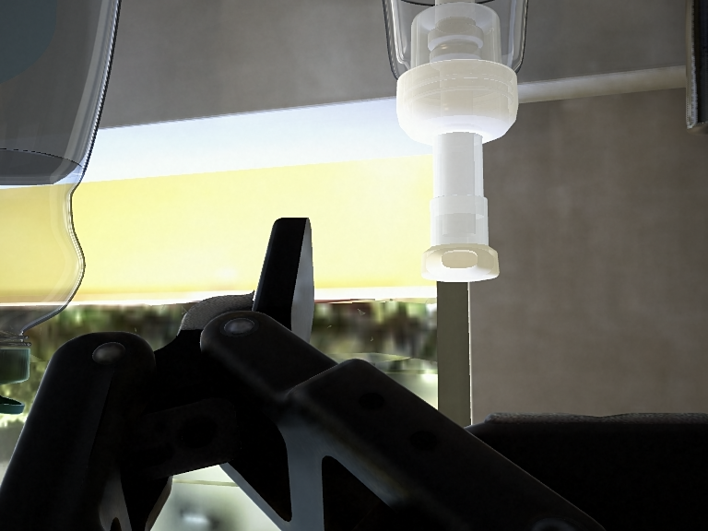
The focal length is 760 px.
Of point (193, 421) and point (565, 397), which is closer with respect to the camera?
point (193, 421)

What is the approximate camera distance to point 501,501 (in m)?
0.077

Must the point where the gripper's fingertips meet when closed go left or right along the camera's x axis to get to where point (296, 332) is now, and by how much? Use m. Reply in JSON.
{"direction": "left", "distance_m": 0.044}

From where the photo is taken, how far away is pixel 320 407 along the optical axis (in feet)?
0.297

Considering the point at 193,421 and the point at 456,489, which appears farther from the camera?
the point at 193,421

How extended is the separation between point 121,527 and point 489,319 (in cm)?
24.4

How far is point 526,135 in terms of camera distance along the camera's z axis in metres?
0.326

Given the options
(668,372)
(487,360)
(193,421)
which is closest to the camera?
(193,421)

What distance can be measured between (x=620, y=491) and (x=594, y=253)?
0.238m

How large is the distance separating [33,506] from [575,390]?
260 mm

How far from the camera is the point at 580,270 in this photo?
12.36 inches

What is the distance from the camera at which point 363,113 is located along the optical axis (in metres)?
0.343

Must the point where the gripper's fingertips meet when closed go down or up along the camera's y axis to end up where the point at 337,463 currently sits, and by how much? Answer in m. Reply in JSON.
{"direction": "down", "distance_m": 0.033}

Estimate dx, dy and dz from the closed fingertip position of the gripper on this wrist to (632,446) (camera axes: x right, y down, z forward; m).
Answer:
(0.000, 0.030, -0.076)

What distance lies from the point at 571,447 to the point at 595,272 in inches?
9.10

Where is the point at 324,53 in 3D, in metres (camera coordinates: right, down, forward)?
(-0.013, -0.093, 0.333)

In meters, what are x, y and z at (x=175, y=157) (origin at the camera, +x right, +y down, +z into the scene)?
(-0.099, -0.060, 0.421)

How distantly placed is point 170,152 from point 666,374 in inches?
10.60

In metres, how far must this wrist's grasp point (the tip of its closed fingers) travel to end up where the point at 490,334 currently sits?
0.159

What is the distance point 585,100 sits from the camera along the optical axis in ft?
1.049

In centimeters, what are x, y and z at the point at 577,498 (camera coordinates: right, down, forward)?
(2.5, 2.6, 8.6)

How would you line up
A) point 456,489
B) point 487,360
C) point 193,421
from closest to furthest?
1. point 456,489
2. point 193,421
3. point 487,360

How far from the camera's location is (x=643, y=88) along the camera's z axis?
0.310 meters

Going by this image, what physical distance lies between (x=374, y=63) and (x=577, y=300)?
0.131 meters

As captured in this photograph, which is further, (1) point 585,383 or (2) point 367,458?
(1) point 585,383

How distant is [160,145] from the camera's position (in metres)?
0.396

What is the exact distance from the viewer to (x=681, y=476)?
0.292 feet
